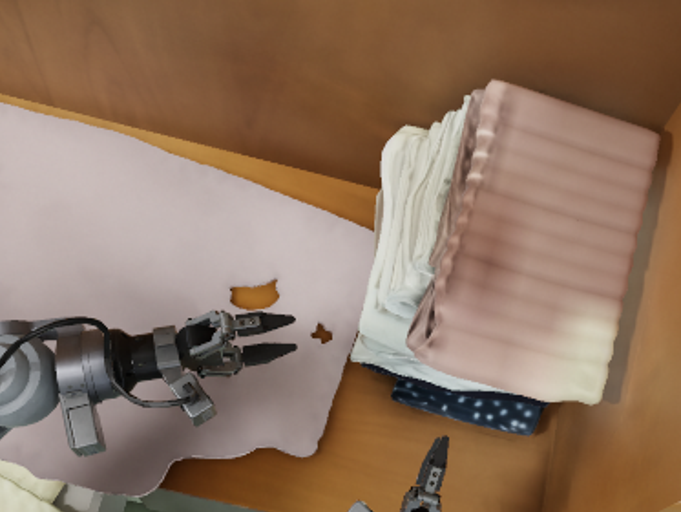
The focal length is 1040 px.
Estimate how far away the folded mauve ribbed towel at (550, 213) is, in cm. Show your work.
Physical span ~ 35.4 cm
Edge pixels: (503, 390), (580, 106)
Span in pixels = sqrt((580 - 503)**2 + (390 - 106)**2) = 294 px
Distance = focal length * physical span / span in pixels = 1040 * 35.4 / 294 = 125.2 cm
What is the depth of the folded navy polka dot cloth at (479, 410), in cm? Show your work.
Physical span ~ 22.0 cm
Edge pixels: (392, 393), (538, 422)
Span in pixels = sqrt((538 - 392)**2 + (422 - 393)**2) = 149 px
Distance = focal length * physical span / span in pixels = 1040 * 22.0 / 149 = 153.6 cm
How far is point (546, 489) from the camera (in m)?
1.549
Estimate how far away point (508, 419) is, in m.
1.535
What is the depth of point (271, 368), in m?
1.520
